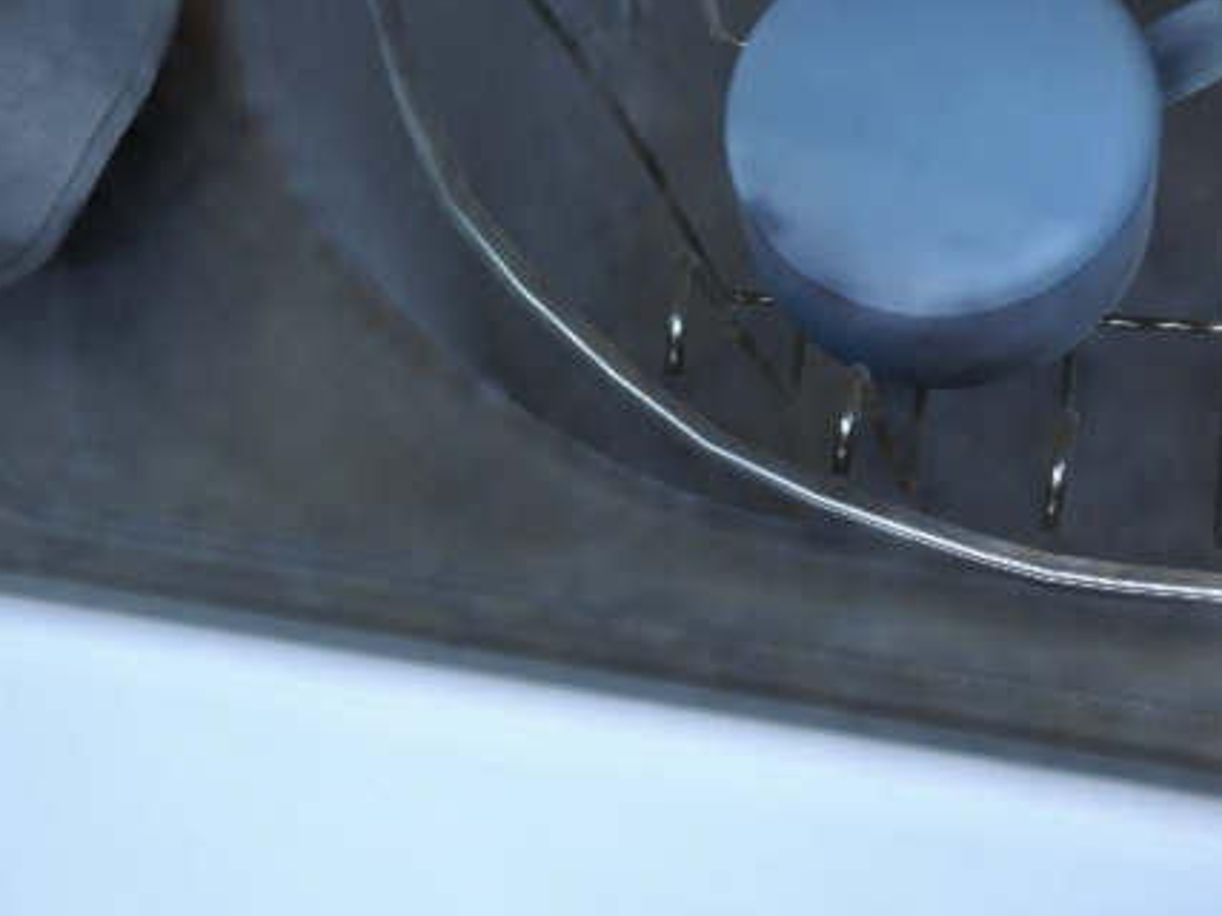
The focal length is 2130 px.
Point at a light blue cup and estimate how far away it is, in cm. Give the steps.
Location: (1008, 227)
Edges: (755, 23), (1147, 245)
Size in the image = √((1147 - 755)² + (245 - 23)²) = 450 px
Actual size ≈ 7.7 cm
Depth = focal length × actual size / size in the image = 2130 × 7.7 / 450 = 36.4 cm
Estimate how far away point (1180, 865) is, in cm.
22.3
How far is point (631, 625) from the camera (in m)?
0.247
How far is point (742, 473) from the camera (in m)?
0.261
